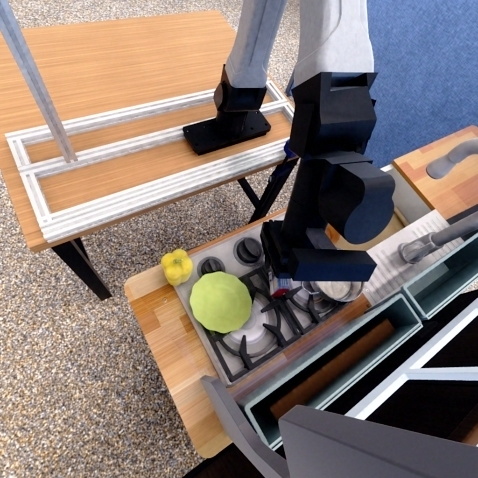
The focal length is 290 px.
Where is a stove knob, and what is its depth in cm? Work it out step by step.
Location: (248, 247)
Opposite edges: (236, 250), (261, 250)
Apparent span = 261 - 236 = 25 px
Actual span: about 4.7 cm
Depth = focal length * actual span / apparent span = 290 * 4.7 / 25 = 54.5 cm
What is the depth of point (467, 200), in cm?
73.2
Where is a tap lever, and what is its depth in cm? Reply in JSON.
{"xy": [418, 253], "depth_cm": 54.0}
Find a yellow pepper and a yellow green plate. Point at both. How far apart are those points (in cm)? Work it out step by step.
Yellow pepper: at (183, 268), depth: about 43.1 cm
Yellow green plate: at (228, 303), depth: about 46.0 cm
Offset across the image: about 8.8 cm
Depth offset = 46.0 - 43.1 = 2.9 cm
Total distance = sqrt(offset across the image^2 + depth offset^2) = sqrt(8.8^2 + 2.9^2) = 9.3 cm
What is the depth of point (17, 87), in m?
0.60
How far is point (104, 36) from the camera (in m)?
0.72
